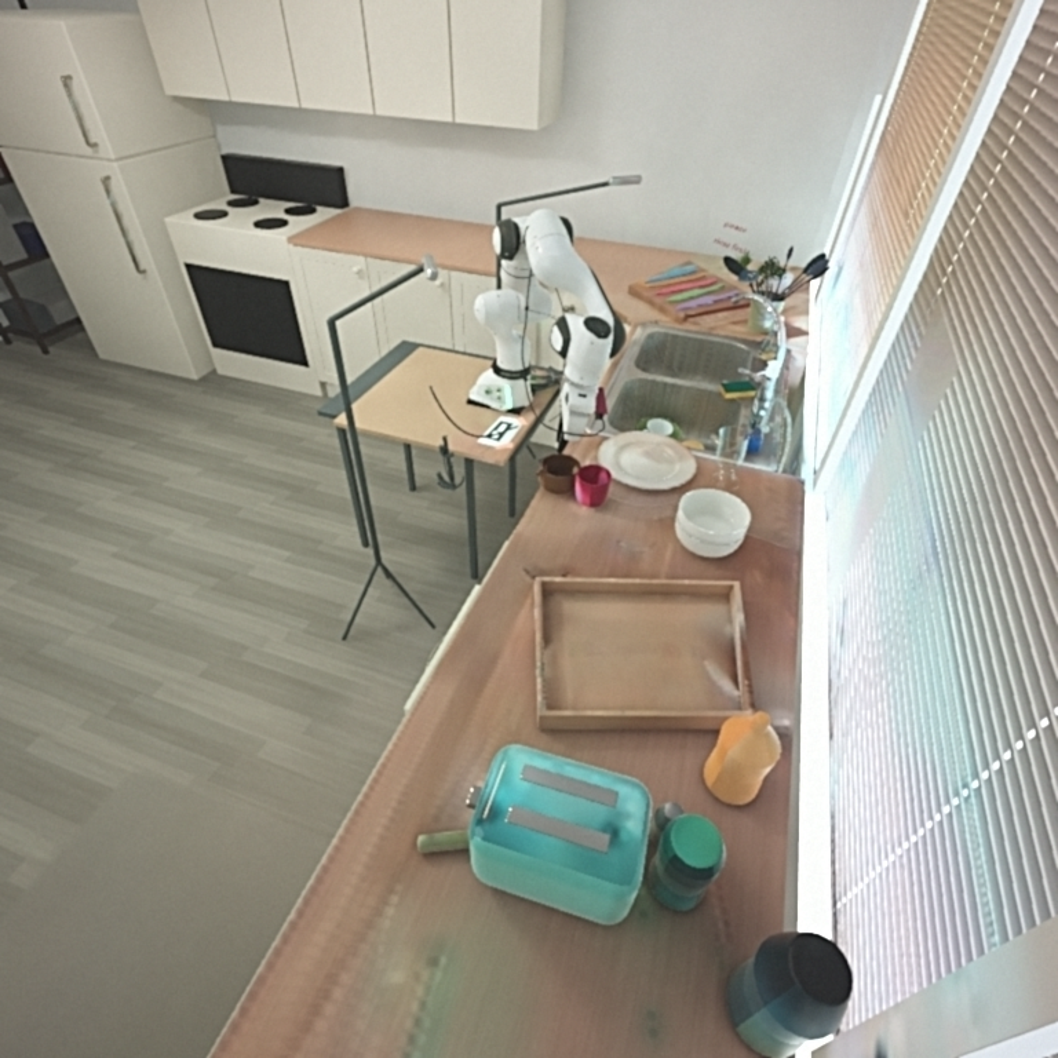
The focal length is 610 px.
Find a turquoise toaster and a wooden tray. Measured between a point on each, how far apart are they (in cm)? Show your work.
Turquoise toaster: at (557, 820), depth ~ 80.1 cm
Wooden tray: at (688, 627), depth ~ 124.9 cm
Difference in the image plane ~ 34.1 cm
Depth difference = 124.9 - 80.1 = 44.8 cm
Total distance = sqrt(difference in the image plane**2 + depth difference**2) = sqrt(34.1**2 + 44.8**2) = 56.3 cm
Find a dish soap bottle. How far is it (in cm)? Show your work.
Location: (762, 404)
Edges: (749, 451), (775, 361)
Apparent size = sqrt((775 - 749)**2 + (451 - 361)**2) = 94 px
True size ~ 26.1 cm
Depth = focal length * true size / apparent size = 610 * 26.1 / 94 = 169.4 cm
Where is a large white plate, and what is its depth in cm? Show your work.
Location: (649, 455)
Edges: (597, 460), (695, 460)
Apparent size = 695 - 597 = 98 px
True size ~ 26.9 cm
Depth = focal length * true size / apparent size = 610 * 26.9 / 98 = 167.4 cm
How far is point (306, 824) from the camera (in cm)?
182.0
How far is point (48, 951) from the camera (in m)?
1.570
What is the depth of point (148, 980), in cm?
153.1
